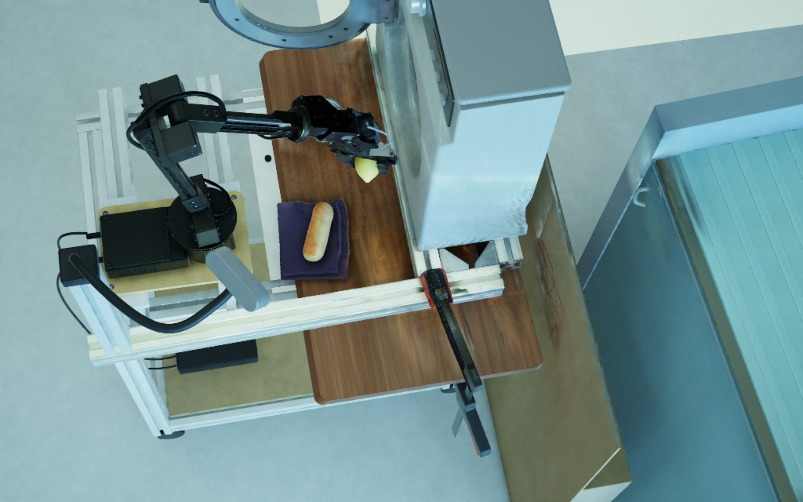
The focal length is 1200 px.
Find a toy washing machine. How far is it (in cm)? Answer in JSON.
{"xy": [510, 95], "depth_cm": 141.8}
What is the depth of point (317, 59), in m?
1.987
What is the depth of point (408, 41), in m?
1.817
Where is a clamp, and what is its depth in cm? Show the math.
Location: (434, 280)
Opposite edges: (438, 268), (477, 455)
Size in pixels = √((477 - 438)² + (455 - 268)²) = 191 px
Actual size ≈ 29.5 cm
Depth = focal length · actual size / size in pixels = 1200 · 29.5 / 191 = 185.3 cm
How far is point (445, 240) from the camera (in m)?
1.791
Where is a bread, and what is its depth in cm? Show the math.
Location: (319, 239)
Opposite edges: (311, 261), (325, 202)
Size in pixels = √((325 - 311)² + (261 - 202)²) = 61 px
Actual size ≈ 9.8 cm
Depth = focal length · actual size / size in pixels = 1200 · 9.8 / 61 = 192.8 cm
